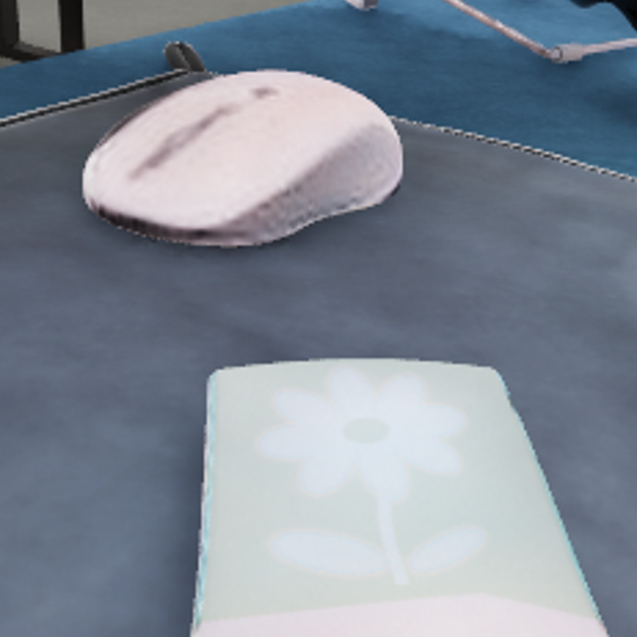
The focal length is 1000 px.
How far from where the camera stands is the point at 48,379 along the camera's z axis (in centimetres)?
20.0

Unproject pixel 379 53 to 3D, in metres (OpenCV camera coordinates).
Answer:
(0.030, -0.128, 0.490)

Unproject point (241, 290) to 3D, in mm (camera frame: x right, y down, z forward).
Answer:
(-18, -6, 241)

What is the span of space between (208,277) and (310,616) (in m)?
0.135

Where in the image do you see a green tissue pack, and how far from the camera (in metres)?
(426, 630), 0.120 metres

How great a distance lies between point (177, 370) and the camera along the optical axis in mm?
208

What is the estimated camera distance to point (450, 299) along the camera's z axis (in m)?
0.244

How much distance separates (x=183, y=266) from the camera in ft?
0.822

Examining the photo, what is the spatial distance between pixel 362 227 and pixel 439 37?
0.951 ft

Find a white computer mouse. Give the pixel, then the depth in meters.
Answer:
(177, 161), 0.263 meters

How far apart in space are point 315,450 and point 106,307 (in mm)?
93

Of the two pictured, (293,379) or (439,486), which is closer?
(439,486)

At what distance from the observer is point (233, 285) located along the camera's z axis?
24.3cm

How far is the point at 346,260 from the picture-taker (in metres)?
0.260

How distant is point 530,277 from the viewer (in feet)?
0.854

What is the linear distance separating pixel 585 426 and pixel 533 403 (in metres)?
0.012

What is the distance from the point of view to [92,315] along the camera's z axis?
0.226m
